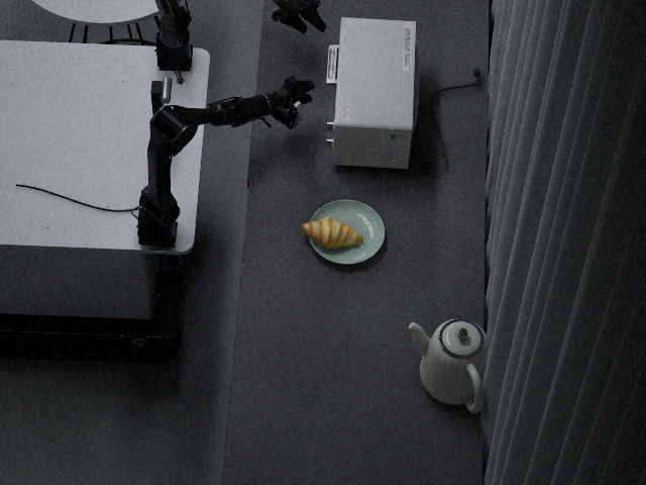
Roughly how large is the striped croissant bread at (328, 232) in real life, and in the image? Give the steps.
Real size: about 13.2 cm
Edge pixels: (307, 222), (354, 245)
Size in the image = sqrt((354 - 307)^2 + (245 - 222)^2) = 52 px
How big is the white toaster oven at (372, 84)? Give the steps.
Real size: about 39.4 cm
Edge pixels: (368, 166), (376, 19)
Size in the image = sqrt((376 - 368)^2 + (166 - 19)^2) = 147 px
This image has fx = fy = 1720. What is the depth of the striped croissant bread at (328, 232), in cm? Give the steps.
Distance = focal length * real size / size in the image = 1720 * 13.2 / 52 = 436.6 cm
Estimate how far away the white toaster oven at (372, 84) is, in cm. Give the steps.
Distance = focal length * real size / size in the image = 1720 * 39.4 / 147 = 461.0 cm
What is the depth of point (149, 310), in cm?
501.2
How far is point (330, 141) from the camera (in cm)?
445.7
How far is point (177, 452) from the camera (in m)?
4.997
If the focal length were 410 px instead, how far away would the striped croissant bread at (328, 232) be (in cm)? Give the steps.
Distance = focal length * real size / size in the image = 410 * 13.2 / 52 = 104.1 cm
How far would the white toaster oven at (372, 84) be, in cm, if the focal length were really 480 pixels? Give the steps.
Distance = focal length * real size / size in the image = 480 * 39.4 / 147 = 128.7 cm
